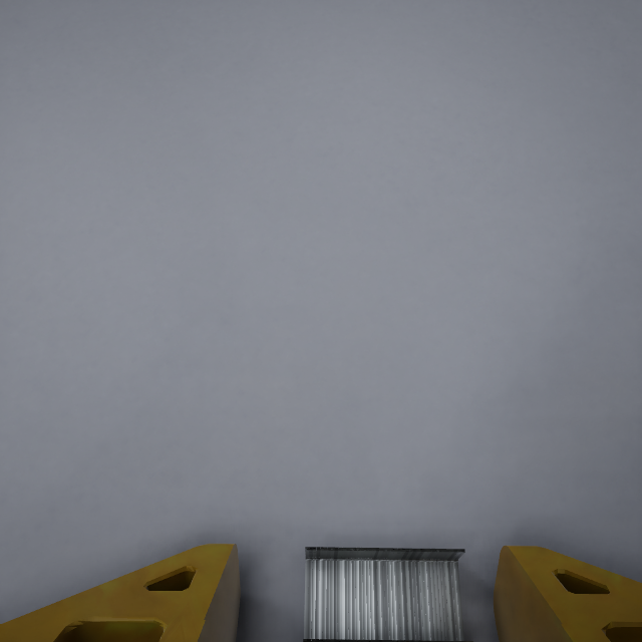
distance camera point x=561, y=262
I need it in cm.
Around 13.3 cm.
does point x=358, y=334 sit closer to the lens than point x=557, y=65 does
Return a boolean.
true
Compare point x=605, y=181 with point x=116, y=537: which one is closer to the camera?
I'd say point x=116, y=537.
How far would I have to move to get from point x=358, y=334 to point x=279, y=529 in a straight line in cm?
3.8 cm or so.
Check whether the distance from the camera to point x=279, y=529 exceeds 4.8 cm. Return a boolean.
true
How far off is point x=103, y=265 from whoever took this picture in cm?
About 13.2 cm.
